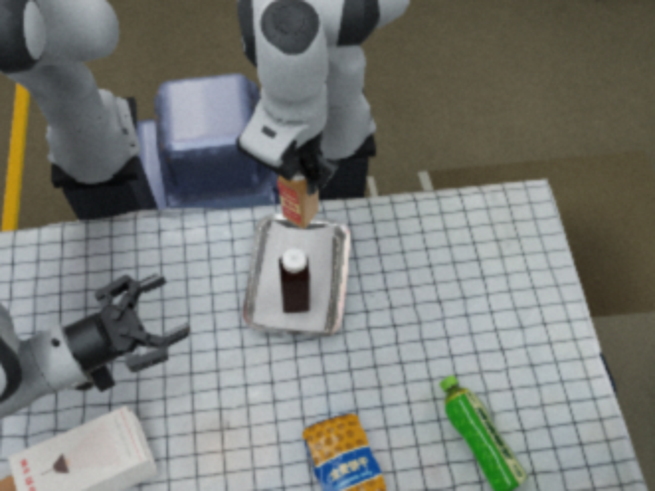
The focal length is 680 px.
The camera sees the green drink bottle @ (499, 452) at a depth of 1.1 meters.
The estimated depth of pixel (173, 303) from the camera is 1.3 meters.
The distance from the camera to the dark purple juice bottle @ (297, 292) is 1.2 meters.
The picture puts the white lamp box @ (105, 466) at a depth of 1.0 meters.
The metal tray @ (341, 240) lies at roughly 1.3 meters from the camera.
